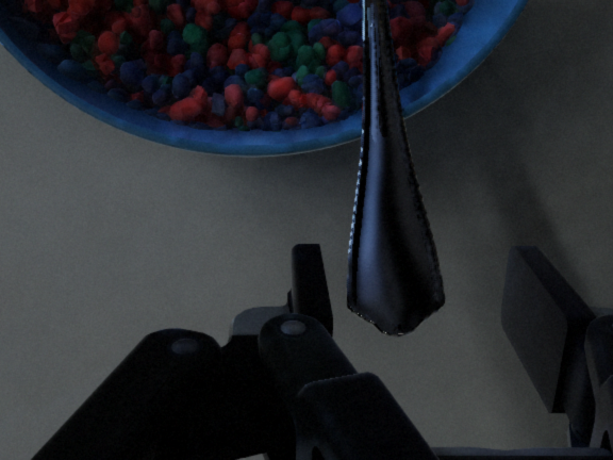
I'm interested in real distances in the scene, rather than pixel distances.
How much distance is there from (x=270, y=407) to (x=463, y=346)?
14.1cm

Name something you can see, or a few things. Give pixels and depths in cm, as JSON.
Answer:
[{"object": "gravel", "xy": [119, 59], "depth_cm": 20.9}, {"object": "silver spoon", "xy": [400, 250], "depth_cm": 16.8}, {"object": "blue bowl", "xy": [68, 88], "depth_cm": 19.3}]

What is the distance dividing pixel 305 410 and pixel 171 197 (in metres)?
0.164

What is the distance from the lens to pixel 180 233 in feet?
0.820

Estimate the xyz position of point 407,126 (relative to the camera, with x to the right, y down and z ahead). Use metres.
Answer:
(0.036, -0.037, 0.257)

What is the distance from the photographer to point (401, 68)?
0.710ft

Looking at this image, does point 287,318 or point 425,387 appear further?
point 425,387

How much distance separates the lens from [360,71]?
22.0cm

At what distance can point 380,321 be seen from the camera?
0.161m

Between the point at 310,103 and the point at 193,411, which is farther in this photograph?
the point at 310,103

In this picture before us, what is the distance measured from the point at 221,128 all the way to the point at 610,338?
127 millimetres

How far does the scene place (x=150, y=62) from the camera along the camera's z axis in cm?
22.1

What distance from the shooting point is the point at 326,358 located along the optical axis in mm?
113

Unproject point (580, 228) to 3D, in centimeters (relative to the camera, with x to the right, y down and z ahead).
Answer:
(9.7, -0.1, 25.4)

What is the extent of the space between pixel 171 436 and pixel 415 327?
0.064 m

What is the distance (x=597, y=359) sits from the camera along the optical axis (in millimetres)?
118

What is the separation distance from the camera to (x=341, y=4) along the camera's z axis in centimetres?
22.5

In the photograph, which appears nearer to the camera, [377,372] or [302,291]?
[302,291]
